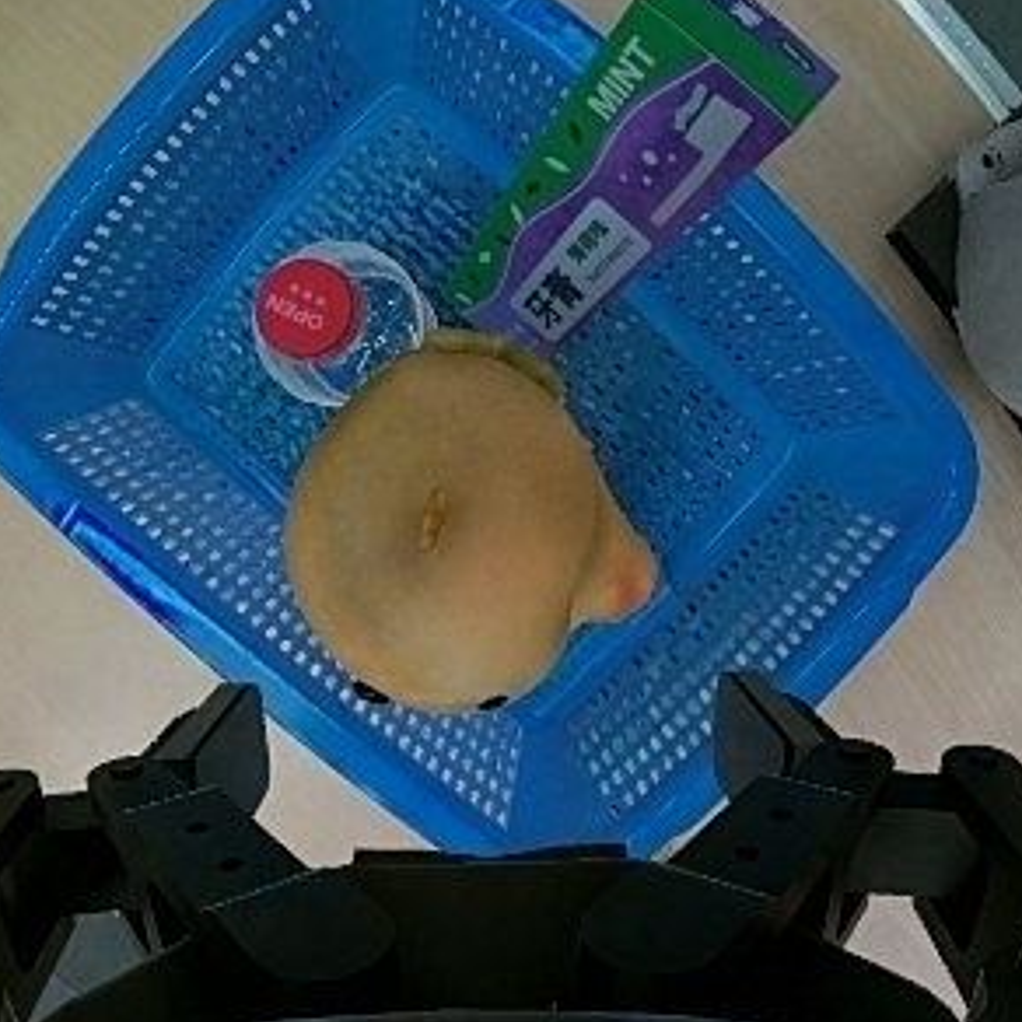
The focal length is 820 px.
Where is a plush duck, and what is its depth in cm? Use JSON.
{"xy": [460, 544], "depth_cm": 18.1}
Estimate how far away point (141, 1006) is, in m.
0.06
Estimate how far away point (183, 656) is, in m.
0.41
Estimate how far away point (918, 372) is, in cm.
27.5
